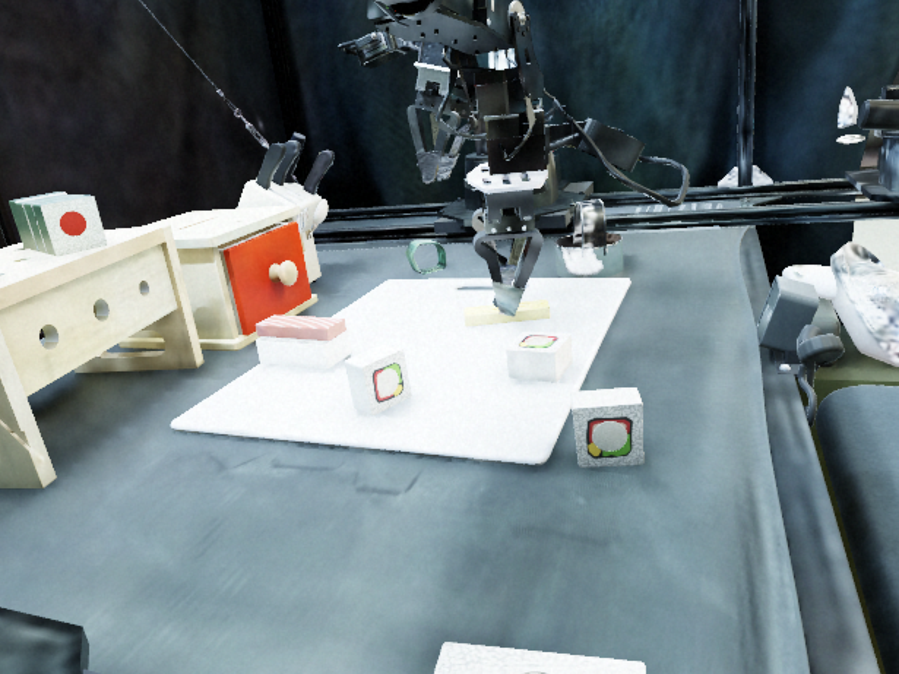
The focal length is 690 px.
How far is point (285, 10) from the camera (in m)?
1.17
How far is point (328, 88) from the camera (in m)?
1.19
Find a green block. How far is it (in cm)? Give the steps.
Location: (65, 221)
Opposite edges: (63, 198), (76, 252)
Size in pixels = √((76 − 63)² + (252 − 198)²) = 56 px
Physical size ≈ 3.8 cm
Distance = focal length × physical size ÷ size in pixels = 690 × 3.8 ÷ 56 = 46.8 cm
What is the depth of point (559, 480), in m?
0.37
